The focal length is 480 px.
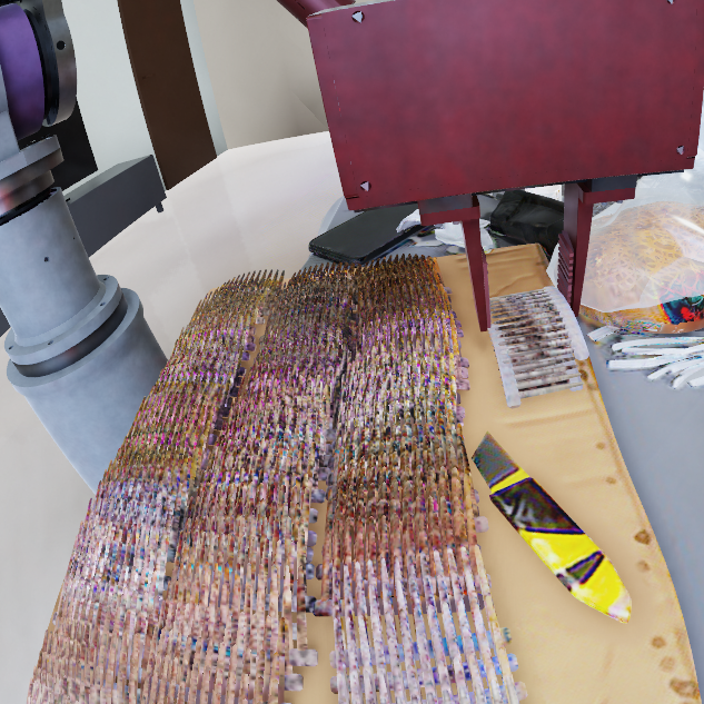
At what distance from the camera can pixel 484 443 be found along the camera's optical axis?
8.79 inches

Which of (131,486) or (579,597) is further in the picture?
(131,486)

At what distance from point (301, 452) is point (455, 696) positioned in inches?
5.31

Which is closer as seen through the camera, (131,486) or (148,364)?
(131,486)

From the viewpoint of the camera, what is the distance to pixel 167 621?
0.576 feet

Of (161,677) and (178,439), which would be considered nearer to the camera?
(161,677)

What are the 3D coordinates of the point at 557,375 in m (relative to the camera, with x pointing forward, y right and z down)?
(0.239, 0.109, 0.015)

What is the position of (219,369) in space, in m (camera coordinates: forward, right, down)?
(0.307, -0.087, 0.013)

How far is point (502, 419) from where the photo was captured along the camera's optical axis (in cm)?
23.3

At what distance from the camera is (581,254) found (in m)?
0.21

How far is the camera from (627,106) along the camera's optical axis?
0.15 metres

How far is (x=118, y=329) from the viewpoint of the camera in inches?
15.80

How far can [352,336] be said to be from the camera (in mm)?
315

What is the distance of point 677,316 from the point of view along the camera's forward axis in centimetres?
23.1

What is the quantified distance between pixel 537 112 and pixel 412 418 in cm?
15.4

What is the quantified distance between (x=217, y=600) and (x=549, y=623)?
0.13m

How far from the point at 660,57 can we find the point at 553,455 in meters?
0.18
